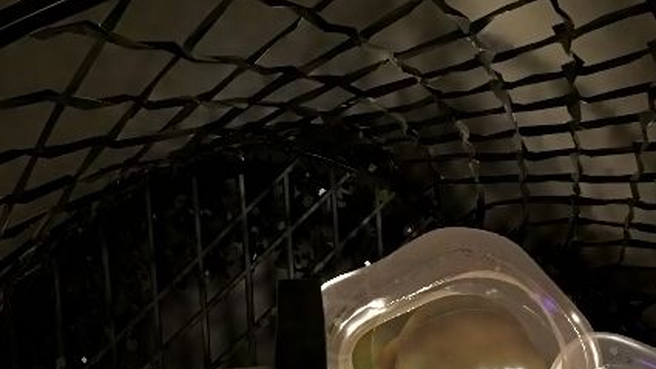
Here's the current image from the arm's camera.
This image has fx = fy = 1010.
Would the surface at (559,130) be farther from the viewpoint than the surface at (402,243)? No.
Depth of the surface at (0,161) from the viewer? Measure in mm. Approximately 98 mm.
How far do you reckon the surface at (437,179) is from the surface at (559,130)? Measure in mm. Approximately 46 mm.
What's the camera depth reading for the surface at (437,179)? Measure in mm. Approximately 185 mm.
